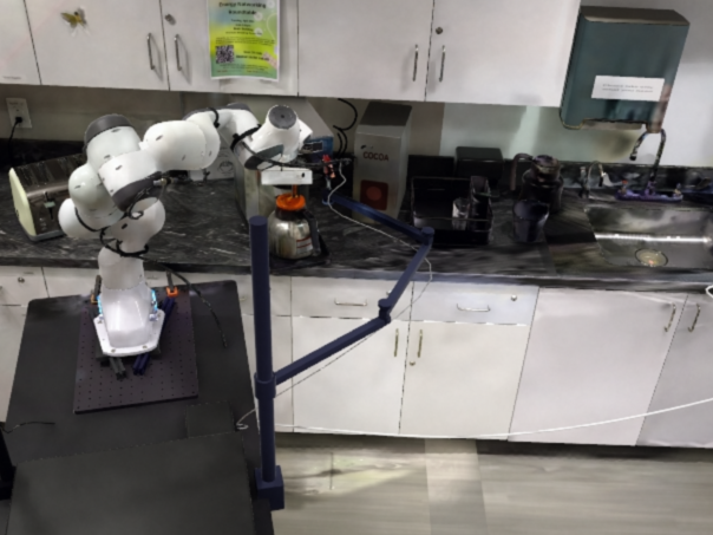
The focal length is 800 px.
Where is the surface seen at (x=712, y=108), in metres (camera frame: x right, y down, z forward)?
(1.276, -0.572, 2.868)

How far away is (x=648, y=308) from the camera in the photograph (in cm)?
263.4

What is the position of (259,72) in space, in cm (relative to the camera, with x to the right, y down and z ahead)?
(-30.0, -60.0, 247.8)

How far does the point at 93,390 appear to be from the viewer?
203.4 centimetres

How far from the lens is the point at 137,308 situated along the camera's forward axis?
2.11m

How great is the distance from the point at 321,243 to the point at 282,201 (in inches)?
8.25

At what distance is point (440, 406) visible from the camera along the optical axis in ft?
9.56

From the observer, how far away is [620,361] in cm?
277.0

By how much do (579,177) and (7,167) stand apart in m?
2.15

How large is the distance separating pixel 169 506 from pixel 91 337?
71.2 centimetres

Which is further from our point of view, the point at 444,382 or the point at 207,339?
the point at 444,382

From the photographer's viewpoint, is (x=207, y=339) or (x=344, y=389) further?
(x=344, y=389)

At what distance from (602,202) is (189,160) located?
175.6cm

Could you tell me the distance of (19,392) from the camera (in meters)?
2.04

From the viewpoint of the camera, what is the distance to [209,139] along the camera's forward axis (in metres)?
1.79

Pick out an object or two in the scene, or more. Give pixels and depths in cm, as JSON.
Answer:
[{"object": "black rectangular basket", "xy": [439, 215], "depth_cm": 282.7}, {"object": "silver coffee pot", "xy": [301, 239], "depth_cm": 251.7}]

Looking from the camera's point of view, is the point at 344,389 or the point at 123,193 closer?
the point at 123,193

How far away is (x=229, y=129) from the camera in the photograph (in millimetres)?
2006
